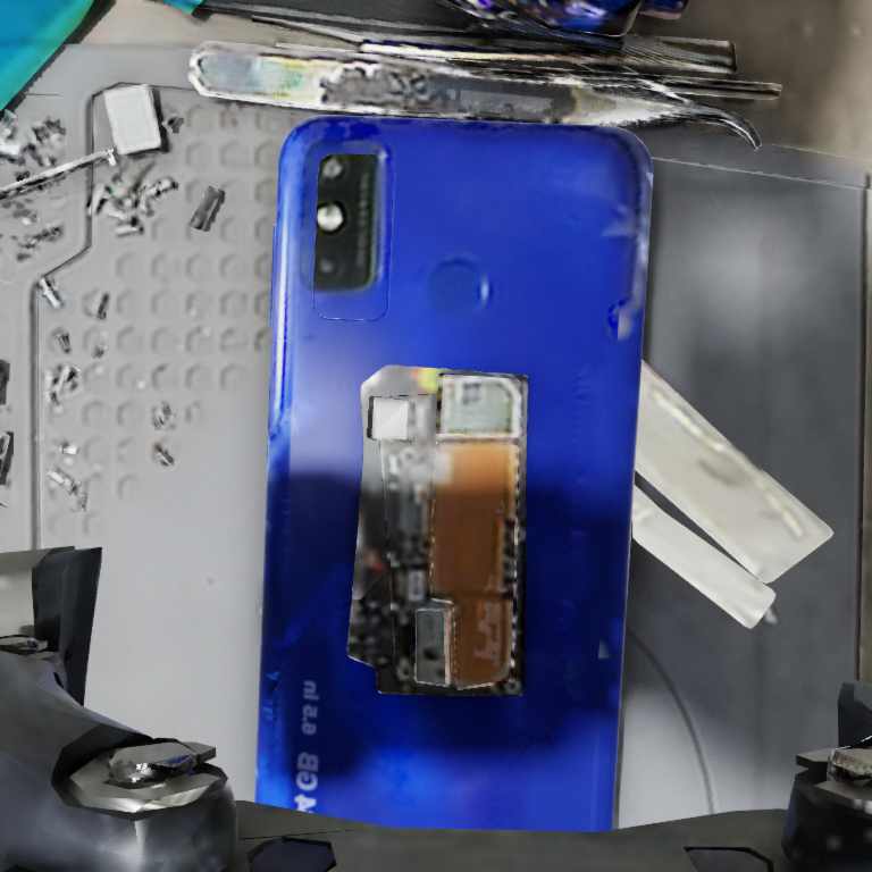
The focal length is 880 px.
The steel tweezers at pixel <488, 101> relative to the end effector axis, up/down, as seen from the wrist camera? (Unit: inches) Round it. 4 in up.
How far does the translucent flat strips at pixel <669, 439> sit from the gripper fingertips? (Unit: inches) Round it. 3 in.
Determine the axial distance between the fingertips and the small white rectangular block at pixel <134, 137>. (Unit: inches) Round it. 2 in.
Find the gripper displacement, left-right and up-down in the camera view, that aligns it with the blue smartphone at pixel <384, 198>. (Unit: inches) Round it. 1 in to the left, then 3 in up.
What do the fingertips have to move, sideways, up/down and forward/back, to reach the small circuit board at pixel <403, 627>? (Unit: inches) Round it. 0 in to the left, then 0 in up, then 2 in forward.
